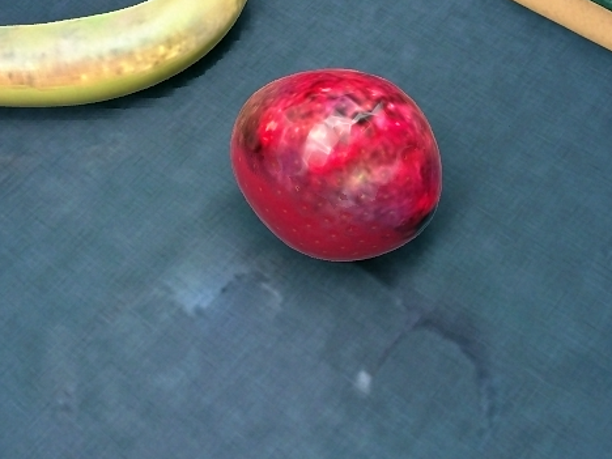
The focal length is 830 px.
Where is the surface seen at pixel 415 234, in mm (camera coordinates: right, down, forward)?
(42, 2, 322)

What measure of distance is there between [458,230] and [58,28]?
201 mm

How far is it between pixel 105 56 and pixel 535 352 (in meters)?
0.23

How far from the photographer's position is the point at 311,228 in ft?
1.02

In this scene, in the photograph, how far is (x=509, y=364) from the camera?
1.076ft

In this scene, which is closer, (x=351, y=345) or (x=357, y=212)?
(x=357, y=212)

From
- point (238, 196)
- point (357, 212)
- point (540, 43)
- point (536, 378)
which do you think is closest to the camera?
point (357, 212)

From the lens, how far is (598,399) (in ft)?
1.04

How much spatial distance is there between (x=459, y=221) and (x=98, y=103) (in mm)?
181

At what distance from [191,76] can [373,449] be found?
20.0cm

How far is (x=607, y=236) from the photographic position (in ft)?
1.15

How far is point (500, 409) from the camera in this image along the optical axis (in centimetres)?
32.0

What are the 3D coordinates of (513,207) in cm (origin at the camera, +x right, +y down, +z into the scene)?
(9.0, -1.0, 36.1)

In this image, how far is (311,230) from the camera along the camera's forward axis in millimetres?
312

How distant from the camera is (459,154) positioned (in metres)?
0.38

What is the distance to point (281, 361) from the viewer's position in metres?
0.34

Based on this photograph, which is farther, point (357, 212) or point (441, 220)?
point (441, 220)

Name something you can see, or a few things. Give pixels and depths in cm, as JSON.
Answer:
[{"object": "yellow banana", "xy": [160, 49], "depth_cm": 38.1}, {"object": "dark red fruit", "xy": [318, 190], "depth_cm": 30.0}]
